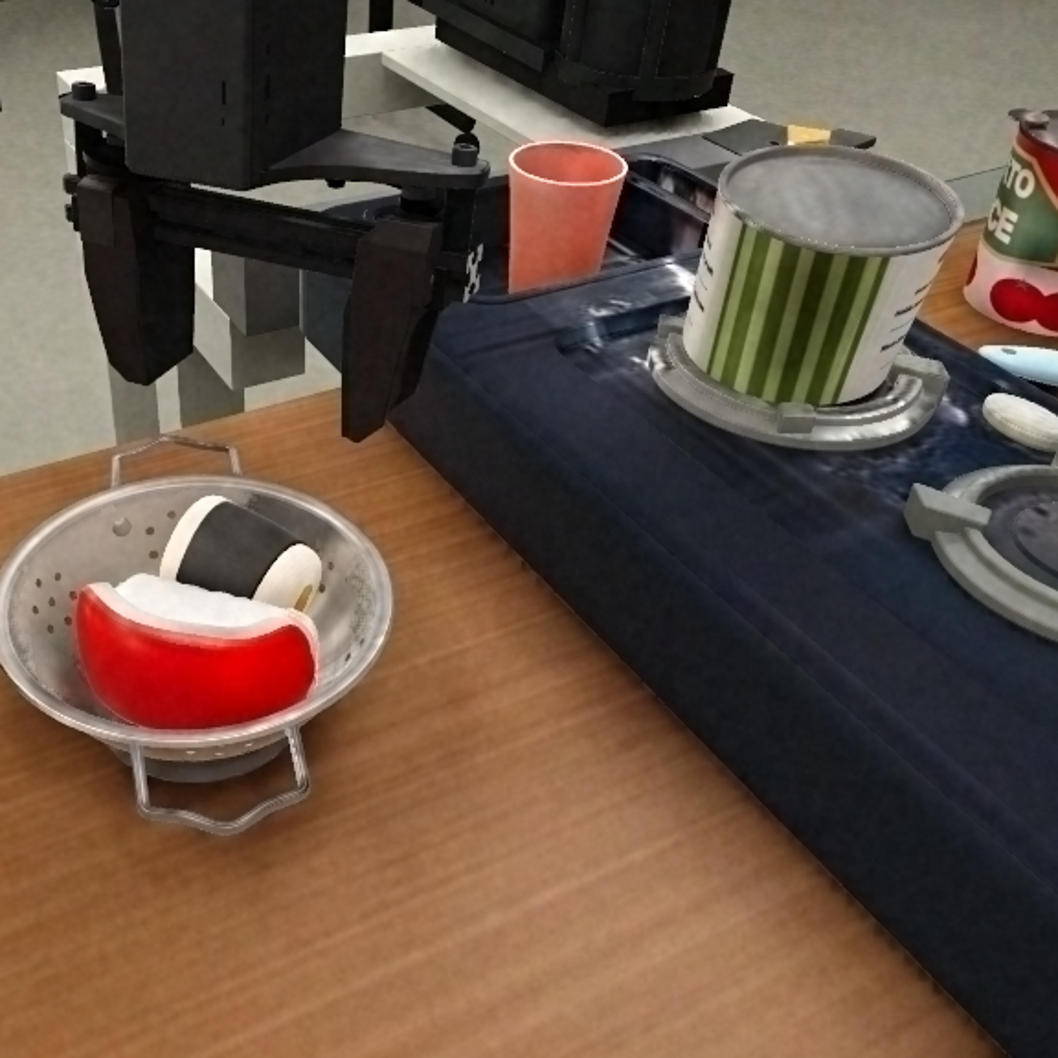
### I need to know which of the silver colander seen at (101,524) and the pink plastic cup seen at (575,188) is farther from the camera. Reply in plain English.
The pink plastic cup, it's more distant.

### How wide is the can seen at (869,243), for grasping purposes, in cm? Reply in plain English.
About 6.1 cm across.

### How far from the pink plastic cup seen at (575,188) is the can seen at (869,243), in cm? Reply in plain English.
~12.1 cm

### Depth estimate for the sushi seen at (236,555), please. Measure in cm. Reply in plain English.
The camera is 30.1 cm from the sushi seen at (236,555).

